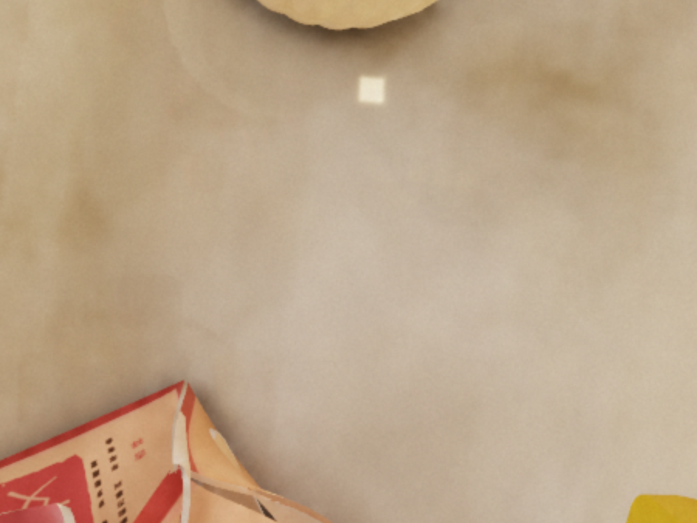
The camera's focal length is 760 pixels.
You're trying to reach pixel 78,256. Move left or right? left
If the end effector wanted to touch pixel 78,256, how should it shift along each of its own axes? Left: 2.4 in / down: 1.6 in / forward: 5.9 in.
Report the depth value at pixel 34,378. Roughly 9.4 in.
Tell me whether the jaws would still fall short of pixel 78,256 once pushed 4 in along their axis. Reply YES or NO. YES.
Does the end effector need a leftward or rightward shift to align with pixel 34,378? Left!
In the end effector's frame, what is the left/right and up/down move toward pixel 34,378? Left: 2.9 in / down: 2.9 in.
